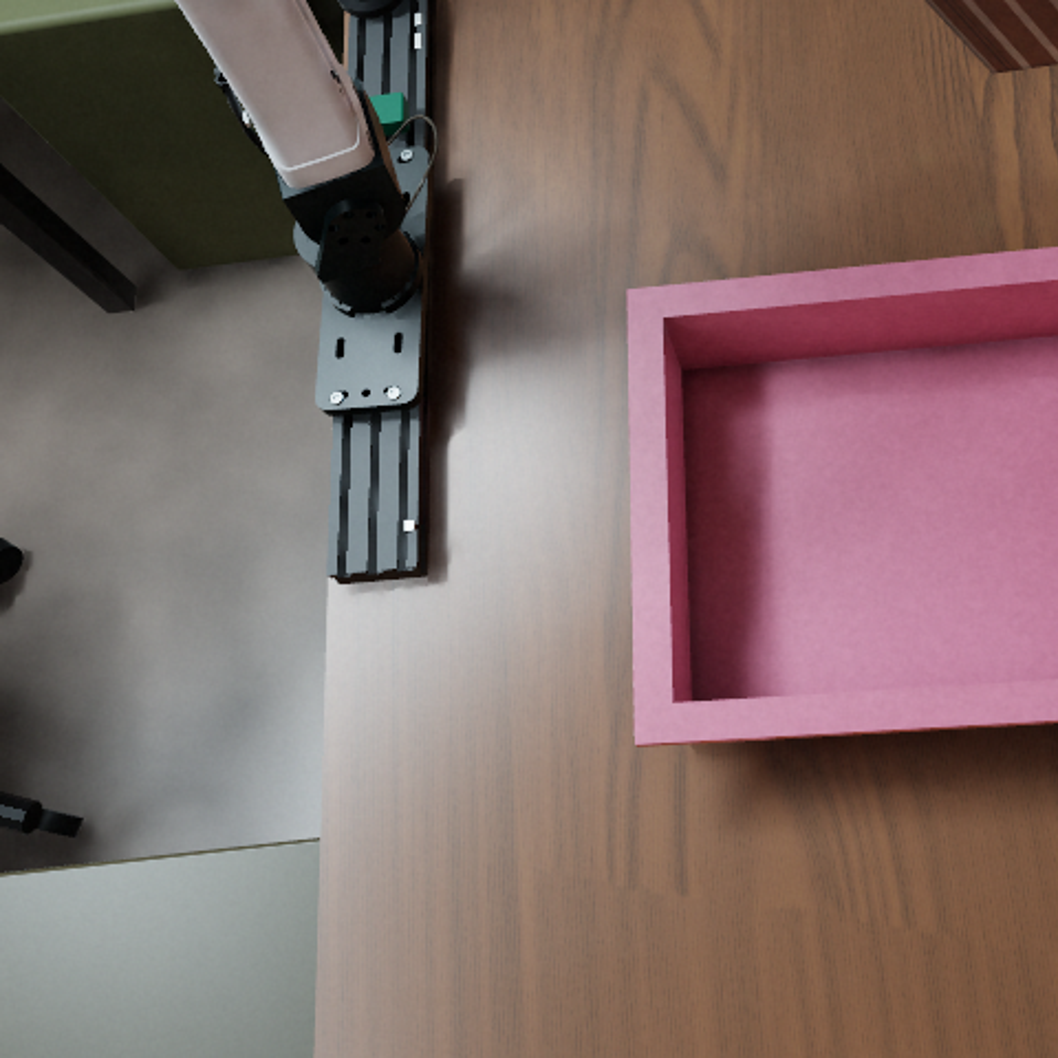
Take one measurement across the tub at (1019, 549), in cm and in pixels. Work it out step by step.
Actual size ~ 28.2 cm
Edges: (955, 257), (982, 727)
Apparent size = sqrt((982 - 955)**2 + (727 - 257)**2) = 471 px
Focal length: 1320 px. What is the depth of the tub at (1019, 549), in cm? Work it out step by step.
Distance = focal length * actual size / apparent size = 1320 * 28.2 / 471 = 79.0 cm
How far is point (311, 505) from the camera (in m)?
1.715
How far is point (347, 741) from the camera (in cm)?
83.1
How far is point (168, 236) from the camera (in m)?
1.769
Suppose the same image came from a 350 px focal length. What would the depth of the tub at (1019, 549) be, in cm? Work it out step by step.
Distance = focal length * actual size / apparent size = 350 * 28.2 / 471 = 21.0 cm
